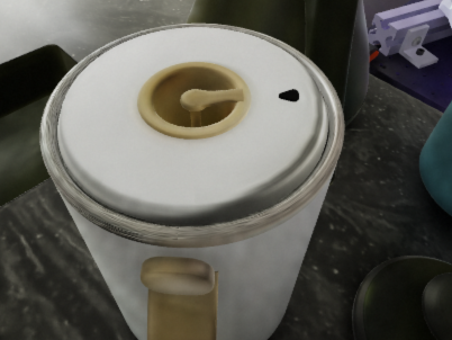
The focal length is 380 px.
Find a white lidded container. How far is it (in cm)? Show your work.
Location: (234, 298)
Opposite edges: (97, 265), (332, 176)
Span in the image = √((332 − 97)² + (265 − 176)²) = 251 px
Physical span ≈ 7.5 cm
Distance from the camera = focal length × physical span ÷ span in the image = 380 × 7.5 ÷ 251 = 11.4 cm
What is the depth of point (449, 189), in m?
0.228
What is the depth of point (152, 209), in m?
0.092
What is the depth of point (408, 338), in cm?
17.7
